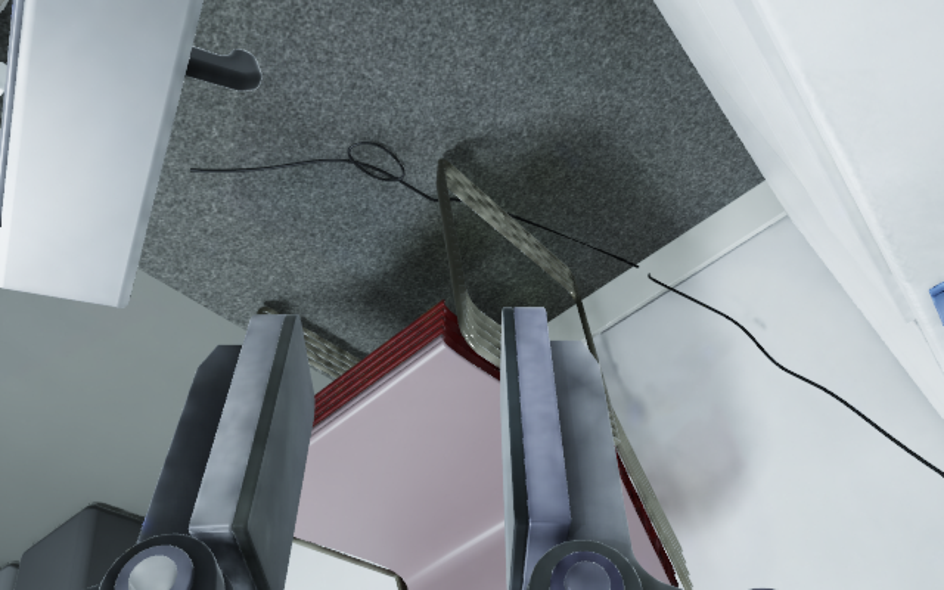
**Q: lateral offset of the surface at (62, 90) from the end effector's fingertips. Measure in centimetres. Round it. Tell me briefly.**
Looks like 5cm to the left.

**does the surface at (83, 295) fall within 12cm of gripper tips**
Yep

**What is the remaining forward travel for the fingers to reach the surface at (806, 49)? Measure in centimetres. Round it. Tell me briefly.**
Approx. 34cm.

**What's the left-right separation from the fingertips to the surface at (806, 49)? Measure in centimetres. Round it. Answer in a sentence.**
I'd say 20cm to the right.

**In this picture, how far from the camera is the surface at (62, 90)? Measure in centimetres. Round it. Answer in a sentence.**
I'd say 12cm.

